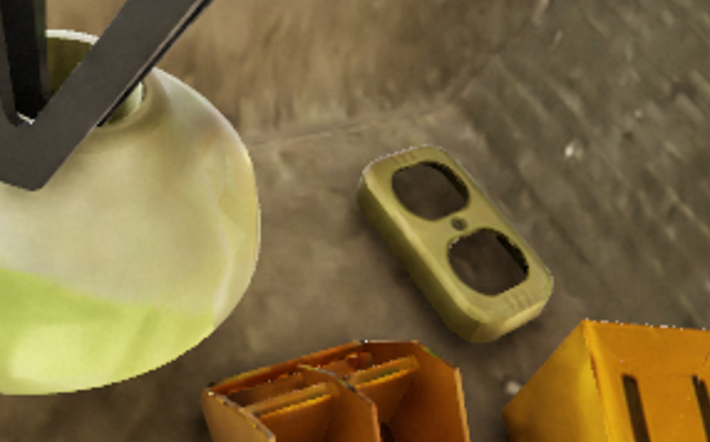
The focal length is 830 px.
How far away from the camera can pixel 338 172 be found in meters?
0.352

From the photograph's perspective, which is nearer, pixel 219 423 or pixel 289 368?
pixel 219 423

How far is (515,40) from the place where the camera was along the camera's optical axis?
0.399 metres

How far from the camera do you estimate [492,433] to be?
0.291 m

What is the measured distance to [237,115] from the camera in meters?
0.354

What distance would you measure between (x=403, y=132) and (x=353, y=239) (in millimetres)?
70

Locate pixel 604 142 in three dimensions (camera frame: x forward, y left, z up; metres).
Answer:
(0.366, -0.114, 0.036)

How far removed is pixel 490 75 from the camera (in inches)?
15.54

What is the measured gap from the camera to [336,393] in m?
0.238

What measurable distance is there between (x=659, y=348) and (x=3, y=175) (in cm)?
19.5

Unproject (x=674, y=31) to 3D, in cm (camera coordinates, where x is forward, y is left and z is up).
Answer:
(38.2, -15.5, 9.2)

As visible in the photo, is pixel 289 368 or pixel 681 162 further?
pixel 681 162

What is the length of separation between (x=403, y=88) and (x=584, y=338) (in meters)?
0.178

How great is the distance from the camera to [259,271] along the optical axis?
31.1 cm

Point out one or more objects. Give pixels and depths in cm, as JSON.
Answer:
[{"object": "small orange box", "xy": [681, 418], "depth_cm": 25.4}, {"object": "white lamp holder", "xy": [135, 299], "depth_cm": 20.1}, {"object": "cream double socket cover plate", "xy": [423, 254], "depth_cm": 31.1}]

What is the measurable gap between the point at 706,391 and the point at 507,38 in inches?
7.97

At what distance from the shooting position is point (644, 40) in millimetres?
384

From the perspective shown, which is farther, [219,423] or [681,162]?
[681,162]
